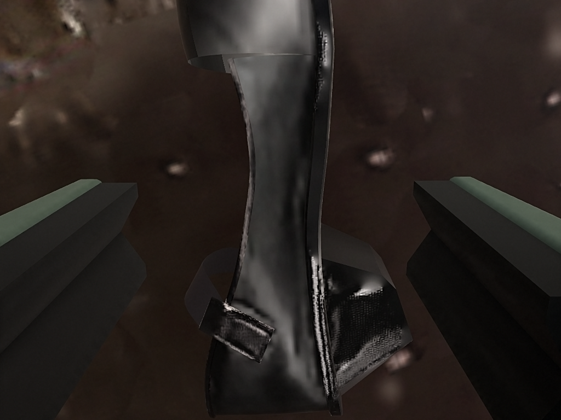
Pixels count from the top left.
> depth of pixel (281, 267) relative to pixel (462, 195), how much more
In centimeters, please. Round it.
The range offset of pixel (281, 267) beyond pixel (462, 195) is 7 cm.
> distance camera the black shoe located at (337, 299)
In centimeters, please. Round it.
The black shoe located at (337, 299) has a depth from the camera of 16 cm.
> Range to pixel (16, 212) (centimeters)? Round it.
Along the camera's viewing axis, pixel (16, 212) is 7 cm out.
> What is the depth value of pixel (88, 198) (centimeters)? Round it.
Seen from the camera, pixel (88, 198) lies at a depth of 8 cm.
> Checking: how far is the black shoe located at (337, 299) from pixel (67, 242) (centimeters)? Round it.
Between the black shoe located at (337, 299) and pixel (67, 242), the distance is 11 cm.
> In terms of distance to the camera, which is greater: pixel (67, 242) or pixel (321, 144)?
In terms of distance to the camera, between pixel (67, 242) and pixel (321, 144) the larger belongs to pixel (321, 144).
